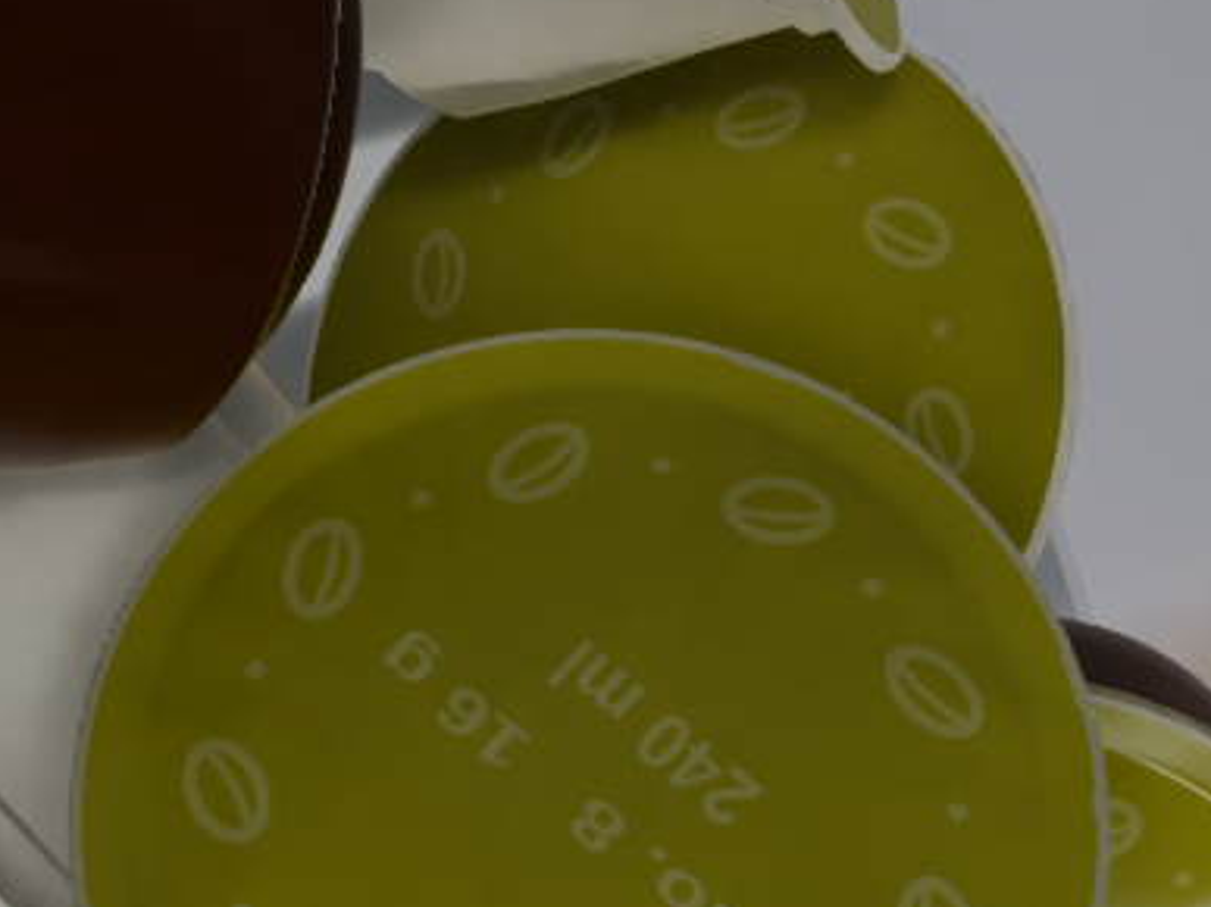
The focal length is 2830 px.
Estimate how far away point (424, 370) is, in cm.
15.9
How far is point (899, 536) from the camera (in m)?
0.157
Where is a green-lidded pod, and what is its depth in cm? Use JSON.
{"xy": [483, 880], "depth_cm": 14.9}
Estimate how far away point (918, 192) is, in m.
0.185
